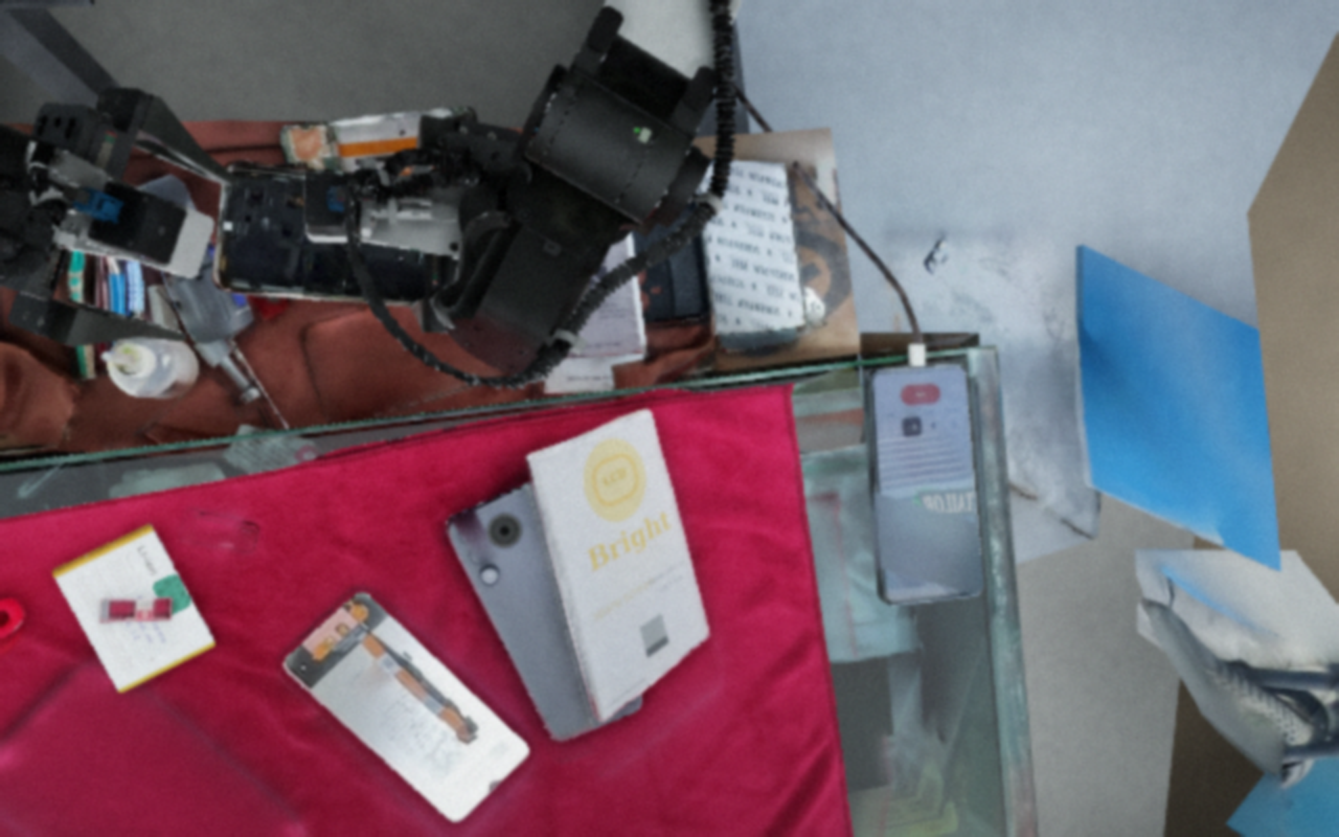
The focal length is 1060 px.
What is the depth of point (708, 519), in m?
0.763
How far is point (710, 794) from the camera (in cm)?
76.7
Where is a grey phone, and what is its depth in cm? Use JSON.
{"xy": [526, 589], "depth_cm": 72.6}
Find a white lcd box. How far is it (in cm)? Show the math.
Location: (609, 467)
Edges: (587, 432), (654, 684)
Size in the image = √((654 − 587)² + (684 − 432)²) = 261 px
Real size ≈ 17.9 cm
Depth = focal length × real size ÷ size in the image = 1060 × 17.9 ÷ 261 = 72.7 cm
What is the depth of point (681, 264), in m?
0.967
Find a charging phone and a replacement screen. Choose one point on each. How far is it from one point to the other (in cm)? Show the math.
Charging phone: pixel (915, 545), depth ≈ 79.0 cm
Replacement screen: pixel (467, 741), depth ≈ 72.5 cm
Difference across the image ≈ 34.4 cm
Depth difference = 79.0 − 72.5 = 6.5 cm
Distance = √(difference across the image² + depth difference²) = √(34.4² + 6.5²) = 35.0 cm
